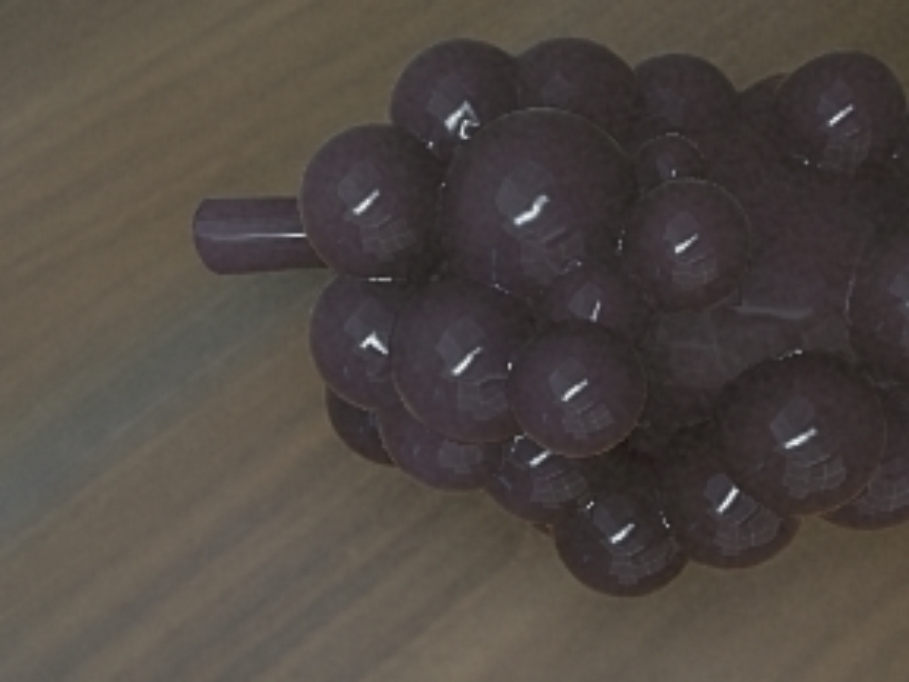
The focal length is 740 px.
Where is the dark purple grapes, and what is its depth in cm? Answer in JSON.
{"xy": [796, 285], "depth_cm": 9.3}
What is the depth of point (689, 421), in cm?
10.9
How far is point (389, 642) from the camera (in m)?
0.129
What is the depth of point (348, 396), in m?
0.101
